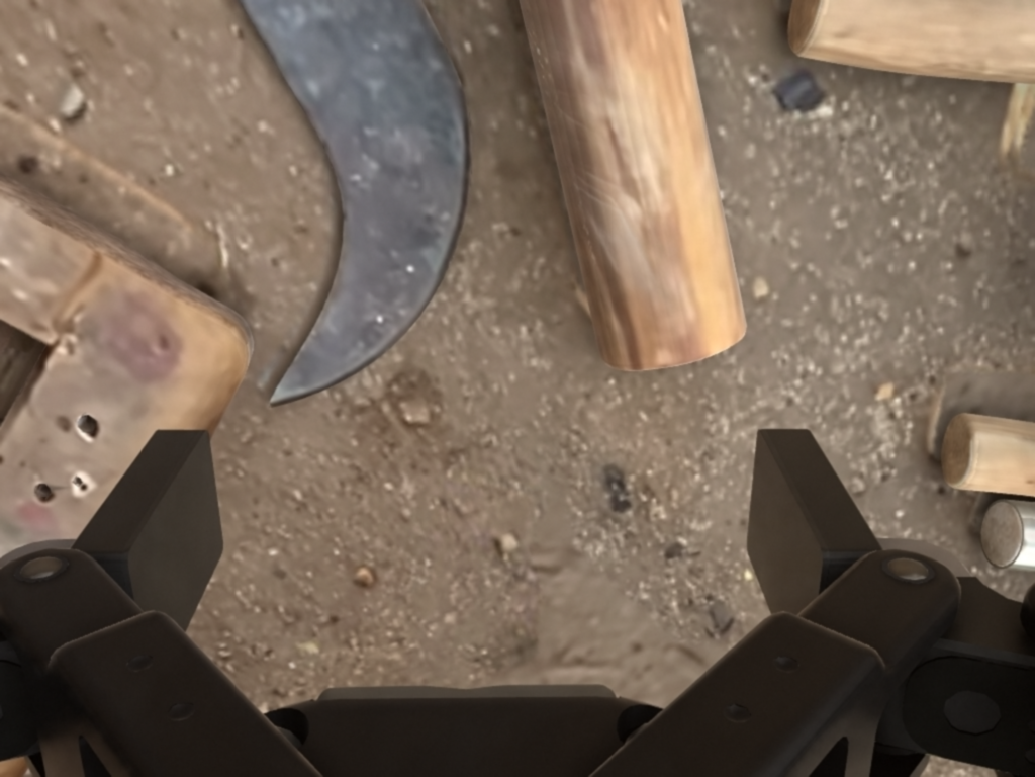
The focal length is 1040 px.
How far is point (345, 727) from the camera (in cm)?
9.9
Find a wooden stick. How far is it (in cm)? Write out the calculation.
Location: (977, 467)
Edge pixels: (986, 491), (993, 416)
Apparent size = √((993 − 986)² + (491 − 416)²) = 75 px
True size ≈ 3.6 cm
Distance = focal length × true size ÷ apparent size = 1040 × 3.6 ÷ 75 = 49.9 cm
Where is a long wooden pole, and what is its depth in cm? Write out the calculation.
Location: (633, 217)
Edge pixels: (563, 190), (713, 159)
Apparent size = √((713 − 563)² + (190 − 159)²) = 153 px
True size ≈ 6.4 cm
Distance = focal length × true size ÷ apparent size = 1040 × 6.4 ÷ 153 = 43.5 cm
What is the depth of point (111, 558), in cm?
12.8
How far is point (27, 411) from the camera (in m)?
0.443
